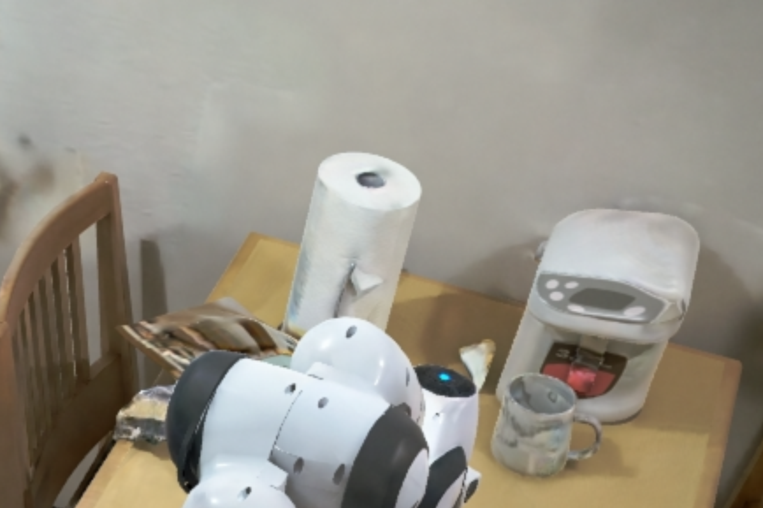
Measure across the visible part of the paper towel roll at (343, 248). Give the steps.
True size ≈ 13.9 cm
Edges: (302, 239), (402, 262)
Size in pixels = √((402 − 302)² + (262 − 239)²) = 103 px
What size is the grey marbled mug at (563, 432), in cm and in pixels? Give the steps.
True size ≈ 13.6 cm
Edges: (499, 415), (601, 443)
Size in pixels = √((601 − 499)² + (443 − 415)²) = 106 px
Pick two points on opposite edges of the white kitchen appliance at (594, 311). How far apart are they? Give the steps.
True size ≈ 19.8 cm
Edges: (530, 293), (673, 334)
Size in pixels = √((673 − 530)² + (334 − 293)²) = 149 px
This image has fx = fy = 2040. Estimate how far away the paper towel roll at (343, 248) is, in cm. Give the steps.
Distance = focal length × true size ÷ size in pixels = 2040 × 13.9 ÷ 103 = 275.3 cm
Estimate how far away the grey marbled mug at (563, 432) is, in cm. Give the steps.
Distance = focal length × true size ÷ size in pixels = 2040 × 13.6 ÷ 106 = 261.7 cm
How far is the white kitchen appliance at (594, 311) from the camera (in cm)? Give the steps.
Distance = focal length × true size ÷ size in pixels = 2040 × 19.8 ÷ 149 = 271.1 cm
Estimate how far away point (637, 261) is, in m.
2.724
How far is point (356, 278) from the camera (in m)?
2.757
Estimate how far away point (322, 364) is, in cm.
168.0
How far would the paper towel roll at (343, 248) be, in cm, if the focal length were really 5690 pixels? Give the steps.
Distance = focal length × true size ÷ size in pixels = 5690 × 13.9 ÷ 103 = 767.9 cm
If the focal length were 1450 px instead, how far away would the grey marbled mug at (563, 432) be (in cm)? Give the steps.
Distance = focal length × true size ÷ size in pixels = 1450 × 13.6 ÷ 106 = 186.0 cm
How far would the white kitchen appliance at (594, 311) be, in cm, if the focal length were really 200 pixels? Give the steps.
Distance = focal length × true size ÷ size in pixels = 200 × 19.8 ÷ 149 = 26.6 cm
